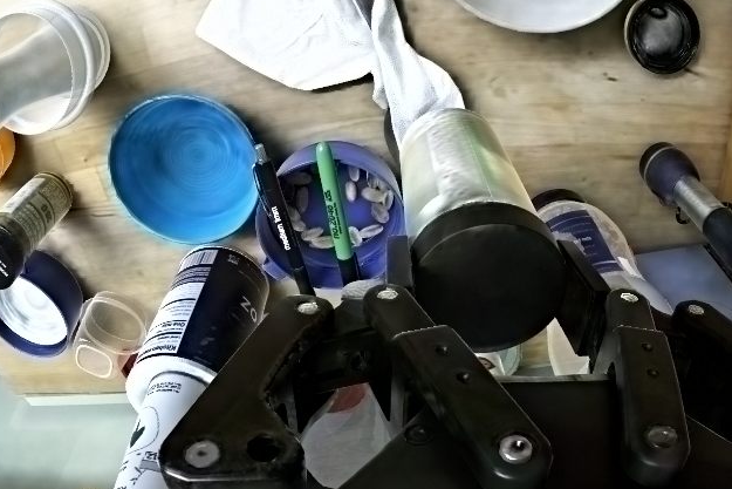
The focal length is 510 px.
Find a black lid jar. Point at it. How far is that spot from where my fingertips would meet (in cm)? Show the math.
Where the fingertips would meet: at (477, 259), depth ≈ 16.8 cm
Black lid jar: at (455, 153), depth ≈ 17.7 cm
Ahead = object depth - fingertip depth = 17.7 - 16.8 = 0.9 cm
Right of the fingertips ≈ -0.6 cm
Down from the fingertips ≈ -3.9 cm
Distance = √(ahead² + right² + down²) = √(0.9² + (-0.6)² + (-3.9)²) = 4.0 cm
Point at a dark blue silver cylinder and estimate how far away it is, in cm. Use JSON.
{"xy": [682, 190], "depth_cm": 32.0}
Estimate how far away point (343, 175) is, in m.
0.38
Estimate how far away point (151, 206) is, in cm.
36.9
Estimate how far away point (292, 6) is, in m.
0.30
